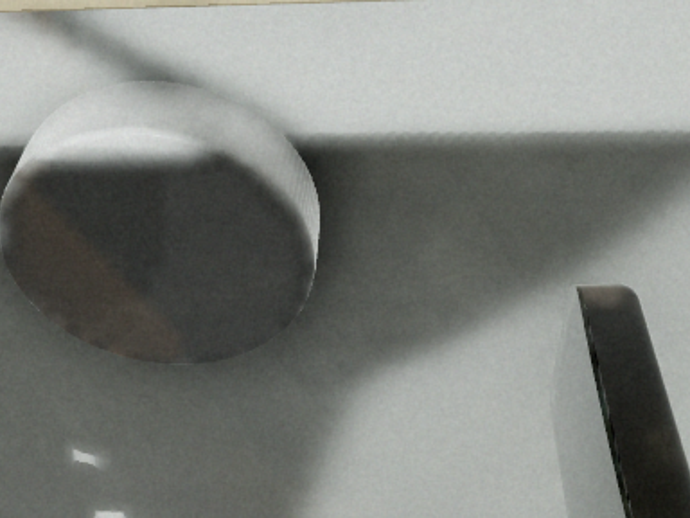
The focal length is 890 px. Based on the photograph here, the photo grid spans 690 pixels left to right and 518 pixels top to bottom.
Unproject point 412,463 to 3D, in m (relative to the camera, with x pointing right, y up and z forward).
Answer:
(0.012, -0.037, 0.162)

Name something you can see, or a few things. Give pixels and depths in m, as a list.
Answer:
- bottle cap (193, 245): 0.115 m

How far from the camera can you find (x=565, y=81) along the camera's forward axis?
11.0 cm

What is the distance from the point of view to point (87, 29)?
0.107 metres

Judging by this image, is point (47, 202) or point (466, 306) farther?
point (466, 306)

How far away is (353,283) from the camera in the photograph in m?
0.133

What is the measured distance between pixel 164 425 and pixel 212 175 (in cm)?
6.5

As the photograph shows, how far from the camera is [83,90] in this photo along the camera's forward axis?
0.113 metres

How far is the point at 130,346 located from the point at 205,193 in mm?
30

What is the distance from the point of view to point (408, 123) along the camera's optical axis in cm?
11.4

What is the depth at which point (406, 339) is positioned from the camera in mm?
141

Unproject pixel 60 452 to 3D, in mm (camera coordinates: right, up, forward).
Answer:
(-51, -35, 163)

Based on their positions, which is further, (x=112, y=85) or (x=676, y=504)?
(x=112, y=85)

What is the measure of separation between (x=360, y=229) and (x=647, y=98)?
0.042 m

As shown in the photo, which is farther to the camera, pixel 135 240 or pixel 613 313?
pixel 135 240

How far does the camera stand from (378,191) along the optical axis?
0.122 m

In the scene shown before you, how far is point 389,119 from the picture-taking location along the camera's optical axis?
0.114 meters

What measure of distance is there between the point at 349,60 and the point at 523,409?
72mm
